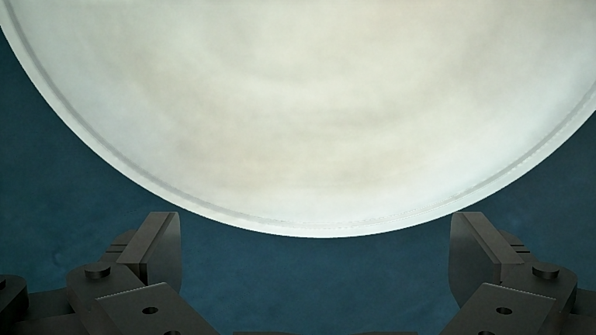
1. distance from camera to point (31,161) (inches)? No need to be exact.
~10 inches
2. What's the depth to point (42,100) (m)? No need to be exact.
~0.24 metres
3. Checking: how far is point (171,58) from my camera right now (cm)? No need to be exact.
~22 centimetres
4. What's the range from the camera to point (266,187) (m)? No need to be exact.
~0.23 metres
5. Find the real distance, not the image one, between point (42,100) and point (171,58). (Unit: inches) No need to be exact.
~2 inches
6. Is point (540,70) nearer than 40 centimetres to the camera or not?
yes
